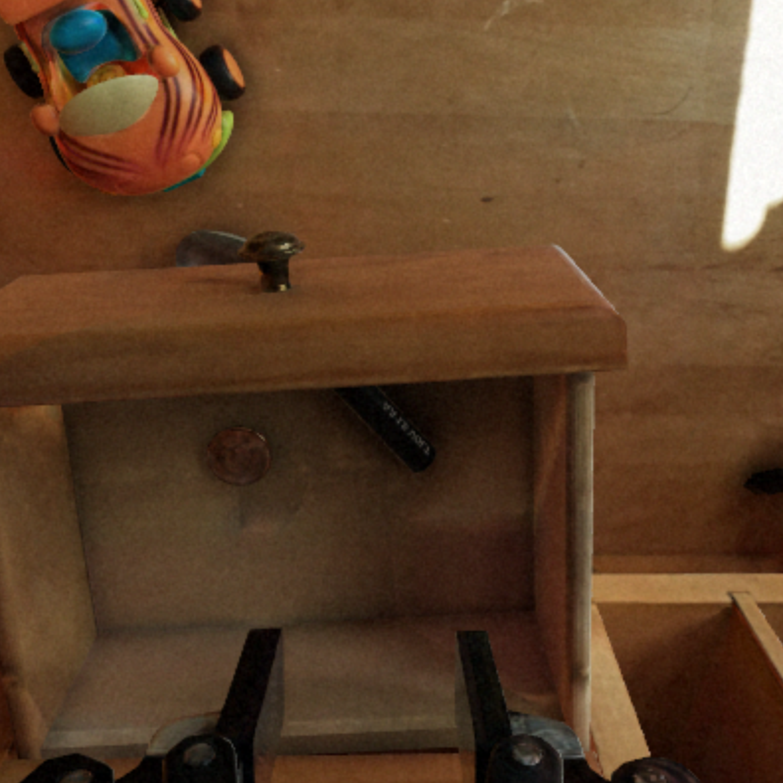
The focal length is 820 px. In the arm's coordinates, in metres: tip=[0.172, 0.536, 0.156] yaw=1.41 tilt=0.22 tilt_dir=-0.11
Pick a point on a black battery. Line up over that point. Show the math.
Black battery: pixel (402, 437)
Going straight down, the gripper lands at: (371, 418)
Offset right in the image ≈ 0.011 m
Offset up in the image ≈ -0.007 m
Image right, in the arm's axes = (cos(yaw), sin(yaw)) = (cos(1.41), sin(1.41)) = (0.160, 0.987)
Image up, in the arm's axes = (-sin(yaw), cos(yaw)) = (-0.987, 0.160)
Move = offset right × image right + offset up × image up = 0.011 × (0.160, 0.987) + (-0.007) × (-0.987, 0.160) = (0.009, 0.010) m
Goal = tip + move = (0.172, 0.536) + (0.009, 0.010) = (0.181, 0.546) m
Length of the move = √(0.009² + 0.010²) = 0.013 m
Lined up already (within 0.02 m)? 0.013 < 0.02, so yes
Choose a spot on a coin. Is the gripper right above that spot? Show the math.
Coin: pixel (252, 457)
Going straight down, the gripper lands at: (371, 418)
Offset right in the image ≈ -0.044 m
Offset up in the image ≈ -0.022 m
Image right, in the arm's axes = (cos(yaw), sin(yaw)) = (cos(1.41), sin(1.41)) = (0.160, 0.987)
Image up, in the arm's axes = (-sin(yaw), cos(yaw)) = (-0.987, 0.160)
Move = offset right × image right + offset up × image up = -0.044 × (0.160, 0.987) + (-0.022) × (-0.987, 0.160) = (0.015, -0.047) m
Goal = tip + move = (0.172, 0.536) + (0.015, -0.047) = (0.187, 0.489) m
Length of the move = √(0.015² + (-0.047)²) = 0.049 m
Lined up (within 0.02 m)? 0.049 ≥ 0.02, so no
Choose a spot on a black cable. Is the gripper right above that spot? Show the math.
Black cable: pixel (762, 483)
Going straight down, the gripper lands at: (371, 418)
Offset right in the image ≈ 0.234 m
Offset up in the image ≈ -0.135 m
Image right, in the arm's axes = (cos(yaw), sin(yaw)) = (cos(1.41), sin(1.41)) = (0.160, 0.987)
Image up, in the arm's axes = (-sin(yaw), cos(yaw)) = (-0.987, 0.160)
Move = offset right × image right + offset up × image up = 0.234 × (0.160, 0.987) + (-0.135) × (-0.987, 0.160) = (0.171, 0.209) m
Goal = tip + move = (0.172, 0.536) + (0.171, 0.209) = (0.343, 0.745) m
Length of the move = √(0.171² + 0.209²) = 0.270 m
Lined up (within 0.02 m)? 0.270 ≥ 0.02, so no
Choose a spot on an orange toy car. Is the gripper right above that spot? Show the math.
Orange toy car: pixel (105, 125)
Going straight down, the gripper lands at: (371, 418)
Offset right in the image ≈ -0.121 m
Offset up in the image ≈ 0.085 m
Image right, in the arm's axes = (cos(yaw), sin(yaw)) = (cos(1.41), sin(1.41)) = (0.160, 0.987)
Image up, in the arm's axes = (-sin(yaw), cos(yaw)) = (-0.987, 0.160)
Move = offset right × image right + offset up × image up = -0.121 × (0.160, 0.987) + 0.085 × (-0.987, 0.160) = (-0.103, -0.106) m
Goal = tip + move = (0.172, 0.536) + (-0.103, -0.106) = (0.069, 0.430) m
Length of the move = √((-0.103)² + (-0.106)²) = 0.148 m
Lined up (within 0.02 m)? 0.148 ≥ 0.02, so no
